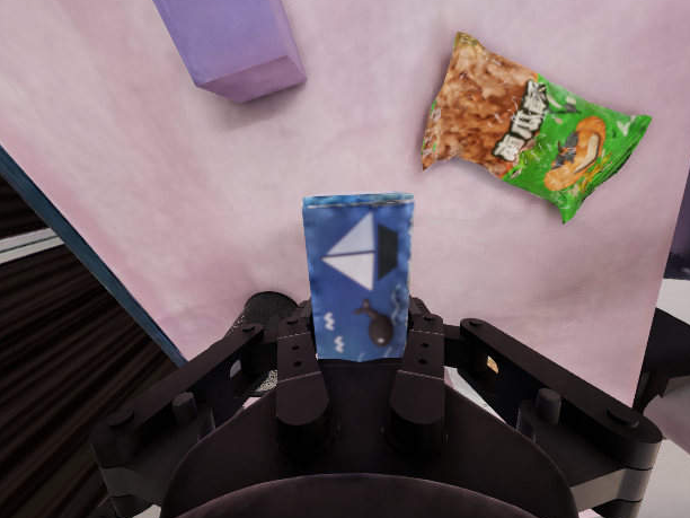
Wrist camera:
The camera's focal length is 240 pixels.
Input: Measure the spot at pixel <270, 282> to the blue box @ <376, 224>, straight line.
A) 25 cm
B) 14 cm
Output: A
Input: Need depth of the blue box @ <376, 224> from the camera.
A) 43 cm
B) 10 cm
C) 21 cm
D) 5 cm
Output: B
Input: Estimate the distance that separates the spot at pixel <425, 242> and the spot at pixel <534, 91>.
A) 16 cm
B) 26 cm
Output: A
